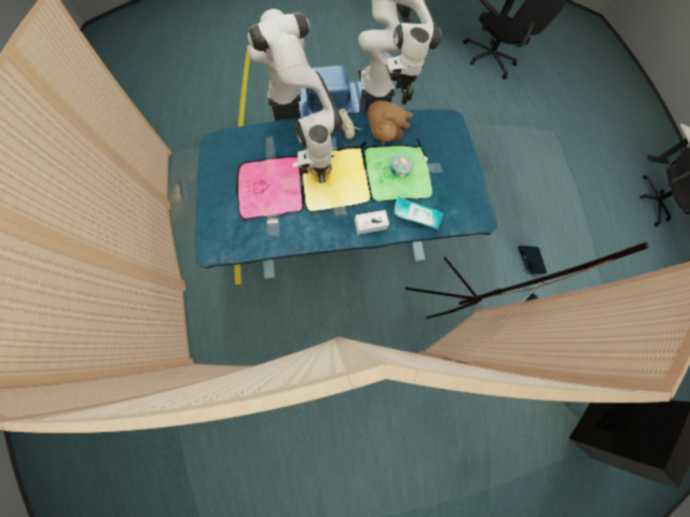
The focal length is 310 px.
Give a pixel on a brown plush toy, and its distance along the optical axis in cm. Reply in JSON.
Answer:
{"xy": [387, 121], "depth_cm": 133.9}

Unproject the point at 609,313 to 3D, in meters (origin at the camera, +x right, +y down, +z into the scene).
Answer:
(0.762, 0.160, 0.666)

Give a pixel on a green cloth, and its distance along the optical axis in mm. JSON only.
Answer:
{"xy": [385, 191], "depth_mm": 1366}

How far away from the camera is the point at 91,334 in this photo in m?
0.930

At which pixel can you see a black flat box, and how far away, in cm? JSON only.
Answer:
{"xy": [537, 269], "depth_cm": 204.9}

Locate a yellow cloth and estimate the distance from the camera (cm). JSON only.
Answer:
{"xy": [345, 172], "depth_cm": 138.0}

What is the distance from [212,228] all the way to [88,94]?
106.3 cm

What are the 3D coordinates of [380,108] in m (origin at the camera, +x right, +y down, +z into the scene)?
(0.162, -0.696, 1.330)

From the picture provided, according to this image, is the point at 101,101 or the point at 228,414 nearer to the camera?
the point at 228,414

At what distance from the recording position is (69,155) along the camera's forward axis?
942 mm

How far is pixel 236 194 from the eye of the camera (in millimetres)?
1342

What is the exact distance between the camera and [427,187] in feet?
4.522

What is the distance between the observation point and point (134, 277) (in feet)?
4.379

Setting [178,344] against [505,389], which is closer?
[505,389]

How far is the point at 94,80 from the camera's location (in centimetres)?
111.3

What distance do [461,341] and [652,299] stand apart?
3.505 ft

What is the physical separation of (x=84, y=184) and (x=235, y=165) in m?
0.744

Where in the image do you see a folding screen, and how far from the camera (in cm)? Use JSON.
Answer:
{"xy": [63, 269], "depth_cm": 81.7}

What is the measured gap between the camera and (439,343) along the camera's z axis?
1828mm

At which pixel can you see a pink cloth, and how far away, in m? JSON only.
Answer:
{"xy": [265, 184], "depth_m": 1.354}

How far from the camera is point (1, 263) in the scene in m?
0.520

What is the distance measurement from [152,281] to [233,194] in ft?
2.394

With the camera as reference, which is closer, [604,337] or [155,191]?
[604,337]
